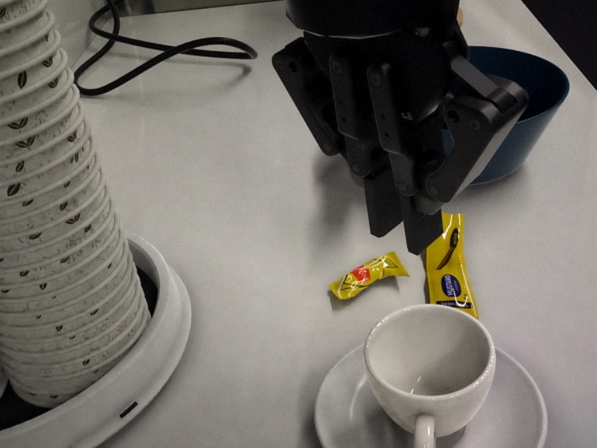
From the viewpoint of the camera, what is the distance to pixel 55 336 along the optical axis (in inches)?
15.10

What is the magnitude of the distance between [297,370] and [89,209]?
15.5 cm

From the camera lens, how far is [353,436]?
373 millimetres

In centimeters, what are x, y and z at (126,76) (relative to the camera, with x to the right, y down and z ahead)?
(-19.5, -16.7, 81.2)

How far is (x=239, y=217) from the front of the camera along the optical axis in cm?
58.1

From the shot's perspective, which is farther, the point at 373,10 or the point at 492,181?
the point at 492,181

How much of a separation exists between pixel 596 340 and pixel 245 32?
0.682 m

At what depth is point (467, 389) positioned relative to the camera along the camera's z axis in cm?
32.9

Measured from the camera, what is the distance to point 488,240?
1.703 ft

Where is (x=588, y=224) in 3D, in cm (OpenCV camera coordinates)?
(21.1, 0.0, 52.3)

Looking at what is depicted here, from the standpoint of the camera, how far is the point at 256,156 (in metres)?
0.668

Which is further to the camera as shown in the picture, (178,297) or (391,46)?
(178,297)

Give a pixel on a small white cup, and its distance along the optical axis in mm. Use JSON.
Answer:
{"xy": [411, 373], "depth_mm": 390}

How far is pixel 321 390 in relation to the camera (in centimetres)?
38.8

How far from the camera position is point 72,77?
0.359 meters

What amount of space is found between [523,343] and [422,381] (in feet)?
0.260

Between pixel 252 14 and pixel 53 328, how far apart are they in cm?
74.7

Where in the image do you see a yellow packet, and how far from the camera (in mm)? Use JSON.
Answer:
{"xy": [353, 286], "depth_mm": 479}

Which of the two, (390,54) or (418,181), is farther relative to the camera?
(418,181)
